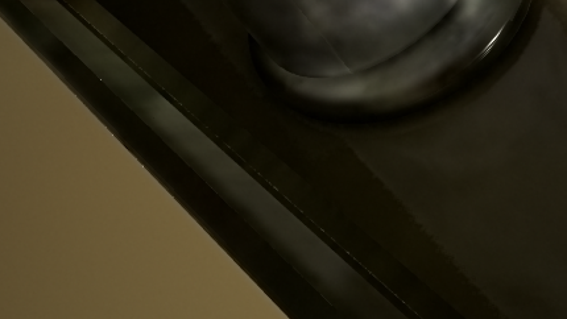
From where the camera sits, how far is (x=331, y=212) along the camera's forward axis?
53.2cm

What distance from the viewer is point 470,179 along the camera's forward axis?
64.2 centimetres

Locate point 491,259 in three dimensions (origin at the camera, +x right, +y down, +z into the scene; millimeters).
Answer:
(85, 41, 607)

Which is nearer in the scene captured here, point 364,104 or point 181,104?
point 181,104

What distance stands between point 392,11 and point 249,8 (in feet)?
0.22

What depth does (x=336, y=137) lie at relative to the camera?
0.71 m

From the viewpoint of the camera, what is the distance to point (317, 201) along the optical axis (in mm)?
540

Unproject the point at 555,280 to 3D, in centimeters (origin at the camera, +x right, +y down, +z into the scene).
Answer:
(10.7, 4.7, 58.1)

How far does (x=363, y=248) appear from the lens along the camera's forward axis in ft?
1.68

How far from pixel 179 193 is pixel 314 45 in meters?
0.18

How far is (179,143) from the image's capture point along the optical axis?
58.7 cm

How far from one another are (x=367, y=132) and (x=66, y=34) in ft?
0.49

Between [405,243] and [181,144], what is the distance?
0.12 meters

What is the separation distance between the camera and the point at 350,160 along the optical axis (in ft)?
2.28

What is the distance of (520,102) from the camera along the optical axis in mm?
654

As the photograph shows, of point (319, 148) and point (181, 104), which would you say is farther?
point (319, 148)
